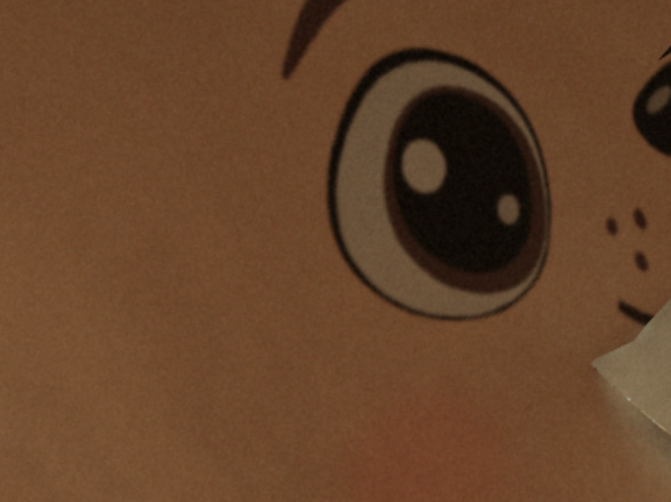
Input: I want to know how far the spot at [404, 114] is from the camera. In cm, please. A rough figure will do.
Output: About 20 cm
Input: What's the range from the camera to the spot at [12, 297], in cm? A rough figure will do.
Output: About 15 cm
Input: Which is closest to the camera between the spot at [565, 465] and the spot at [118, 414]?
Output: The spot at [118, 414]
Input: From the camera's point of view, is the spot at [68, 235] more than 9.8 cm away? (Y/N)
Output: Y
